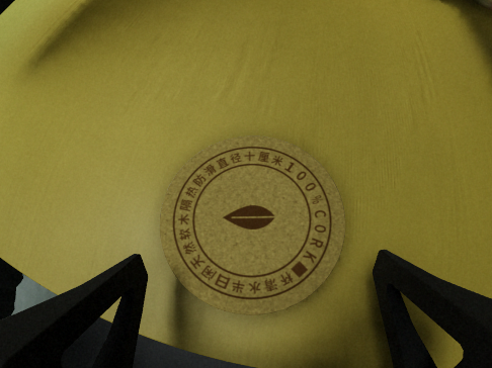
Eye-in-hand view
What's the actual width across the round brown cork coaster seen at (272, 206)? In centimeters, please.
approximately 9.8 cm

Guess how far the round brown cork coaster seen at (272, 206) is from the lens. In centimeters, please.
approximately 14.1 cm

